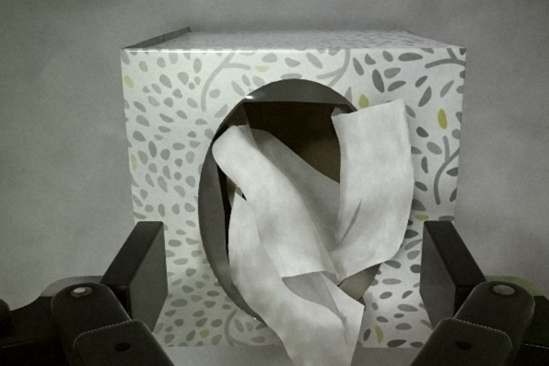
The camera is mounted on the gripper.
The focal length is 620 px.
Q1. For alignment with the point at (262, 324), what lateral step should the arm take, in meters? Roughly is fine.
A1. 0.01m to the left

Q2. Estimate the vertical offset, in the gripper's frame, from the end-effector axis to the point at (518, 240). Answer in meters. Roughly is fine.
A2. 0.07m down

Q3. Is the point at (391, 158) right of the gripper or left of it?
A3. right

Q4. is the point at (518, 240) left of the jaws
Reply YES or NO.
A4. NO

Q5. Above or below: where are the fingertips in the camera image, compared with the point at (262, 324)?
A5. above

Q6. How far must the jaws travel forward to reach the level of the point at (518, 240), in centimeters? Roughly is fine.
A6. approx. 17cm

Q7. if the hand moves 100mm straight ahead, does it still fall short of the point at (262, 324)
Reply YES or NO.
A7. NO

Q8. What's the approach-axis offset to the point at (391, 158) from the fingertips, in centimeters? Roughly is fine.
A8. approx. 3cm

